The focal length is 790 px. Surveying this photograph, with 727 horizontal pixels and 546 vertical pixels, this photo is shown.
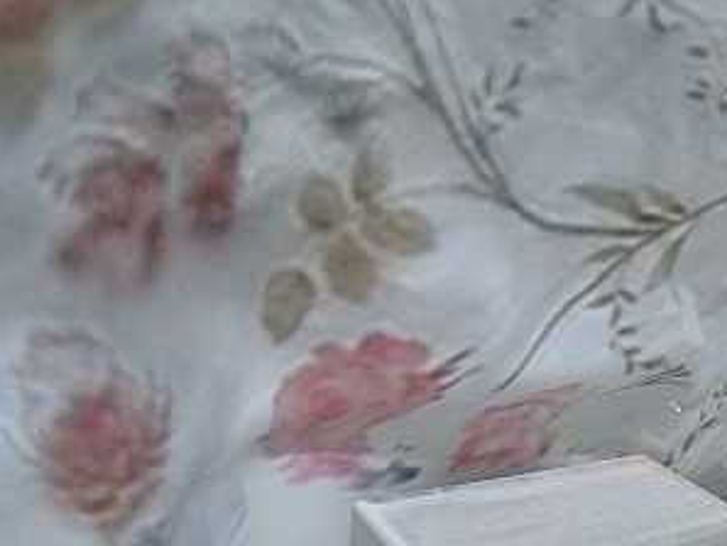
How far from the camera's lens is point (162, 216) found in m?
0.228

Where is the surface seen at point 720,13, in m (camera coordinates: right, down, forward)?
(0.129, -0.101, 0.263)

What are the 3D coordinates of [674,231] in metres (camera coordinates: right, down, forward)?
(0.123, -0.019, 0.297)

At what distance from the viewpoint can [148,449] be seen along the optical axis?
8.99 inches

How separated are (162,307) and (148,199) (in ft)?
0.104

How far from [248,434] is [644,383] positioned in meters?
0.184

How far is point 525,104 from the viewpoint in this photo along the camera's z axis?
0.269 metres

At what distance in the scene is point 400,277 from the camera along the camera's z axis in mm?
270

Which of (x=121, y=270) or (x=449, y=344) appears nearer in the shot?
(x=121, y=270)

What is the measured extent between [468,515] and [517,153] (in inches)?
5.04

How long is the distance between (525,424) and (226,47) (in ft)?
0.692

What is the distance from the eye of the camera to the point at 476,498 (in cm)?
27.4

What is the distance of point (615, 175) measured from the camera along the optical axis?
0.286m

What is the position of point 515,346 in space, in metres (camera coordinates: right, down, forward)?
(0.058, 0.028, 0.298)

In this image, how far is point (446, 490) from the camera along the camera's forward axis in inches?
11.00

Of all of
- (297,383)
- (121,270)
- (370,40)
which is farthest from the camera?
(297,383)

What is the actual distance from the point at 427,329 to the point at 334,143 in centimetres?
7.4

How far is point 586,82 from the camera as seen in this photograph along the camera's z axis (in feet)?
0.893

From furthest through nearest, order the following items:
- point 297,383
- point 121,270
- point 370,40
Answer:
point 297,383
point 370,40
point 121,270

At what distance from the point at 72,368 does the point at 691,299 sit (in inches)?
9.64

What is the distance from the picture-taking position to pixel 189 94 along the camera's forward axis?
0.218m

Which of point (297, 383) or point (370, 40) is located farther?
point (297, 383)
